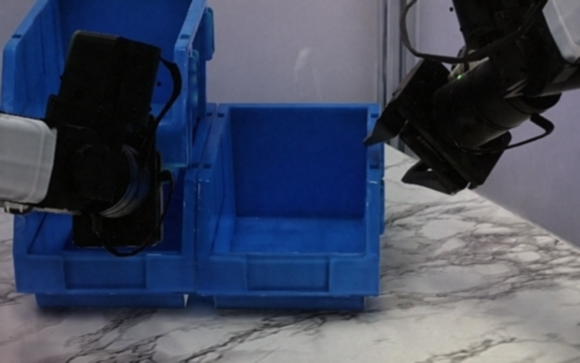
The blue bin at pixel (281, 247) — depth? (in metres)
1.64 m
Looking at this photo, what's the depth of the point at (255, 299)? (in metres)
1.50 m
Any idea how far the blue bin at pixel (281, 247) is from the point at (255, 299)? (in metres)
0.14 m
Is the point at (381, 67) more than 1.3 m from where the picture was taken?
yes
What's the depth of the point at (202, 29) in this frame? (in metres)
1.60 m
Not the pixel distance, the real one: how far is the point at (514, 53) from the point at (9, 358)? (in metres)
0.47 m
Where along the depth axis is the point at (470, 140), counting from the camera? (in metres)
1.43 m
